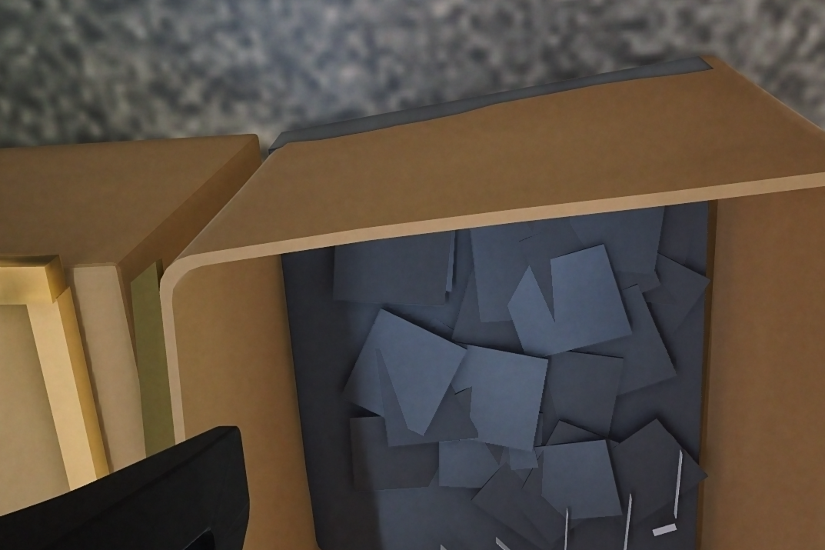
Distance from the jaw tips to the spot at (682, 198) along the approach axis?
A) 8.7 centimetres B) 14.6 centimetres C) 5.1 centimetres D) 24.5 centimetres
D) 24.5 centimetres
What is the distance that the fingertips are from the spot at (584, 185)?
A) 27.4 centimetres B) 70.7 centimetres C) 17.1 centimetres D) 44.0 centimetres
A) 27.4 centimetres
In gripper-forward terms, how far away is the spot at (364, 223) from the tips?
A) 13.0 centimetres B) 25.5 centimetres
B) 25.5 centimetres
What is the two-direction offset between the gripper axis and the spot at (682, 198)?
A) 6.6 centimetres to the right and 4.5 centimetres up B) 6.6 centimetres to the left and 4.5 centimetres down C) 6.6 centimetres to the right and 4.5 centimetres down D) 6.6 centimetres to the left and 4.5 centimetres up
C) 6.6 centimetres to the right and 4.5 centimetres down
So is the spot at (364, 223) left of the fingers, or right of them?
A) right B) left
B) left
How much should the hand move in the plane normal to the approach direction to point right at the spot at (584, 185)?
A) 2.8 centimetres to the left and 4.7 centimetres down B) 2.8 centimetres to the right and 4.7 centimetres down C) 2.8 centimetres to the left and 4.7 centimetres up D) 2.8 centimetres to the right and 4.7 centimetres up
B) 2.8 centimetres to the right and 4.7 centimetres down
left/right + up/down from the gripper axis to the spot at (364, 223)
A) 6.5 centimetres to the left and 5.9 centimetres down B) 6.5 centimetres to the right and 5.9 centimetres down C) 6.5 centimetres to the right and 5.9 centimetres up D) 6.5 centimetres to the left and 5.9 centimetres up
A) 6.5 centimetres to the left and 5.9 centimetres down
